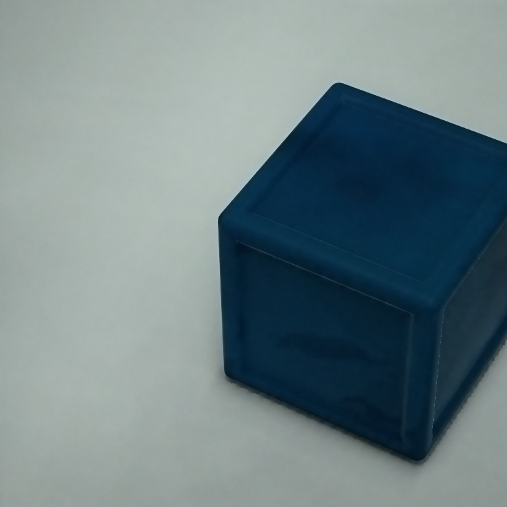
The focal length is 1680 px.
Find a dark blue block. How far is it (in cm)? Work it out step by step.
Location: (340, 274)
Opposite edges: (303, 411), (435, 116)
Span in pixels = sqrt((435 - 303)^2 + (411 - 116)^2) = 323 px
Physical span: about 7.5 cm
Distance = focal length * physical span / span in pixels = 1680 * 7.5 / 323 = 39.0 cm
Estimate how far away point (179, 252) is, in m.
0.433
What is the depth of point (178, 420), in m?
0.394
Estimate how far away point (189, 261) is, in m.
0.431
